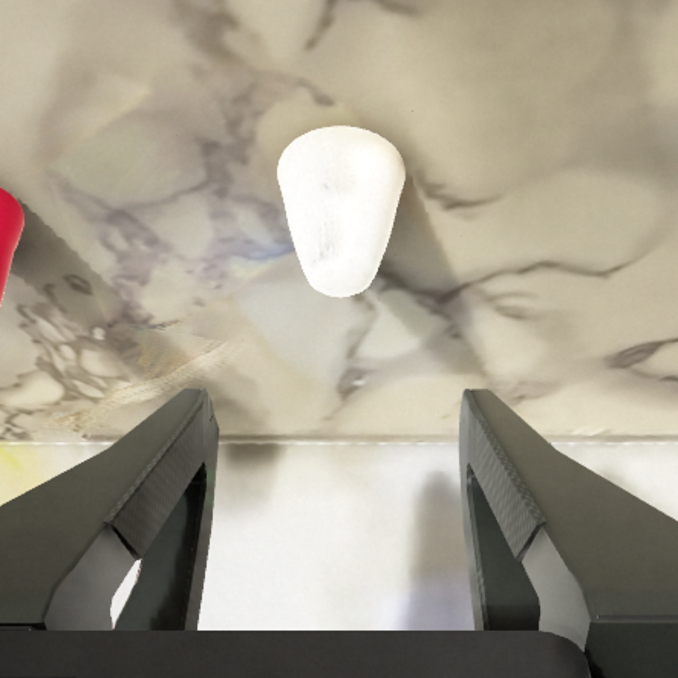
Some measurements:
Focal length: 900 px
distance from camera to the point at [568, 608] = 9.1 centimeters
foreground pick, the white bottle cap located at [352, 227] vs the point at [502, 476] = the point at [502, 476]
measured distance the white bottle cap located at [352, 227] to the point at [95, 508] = 8.0 centimeters
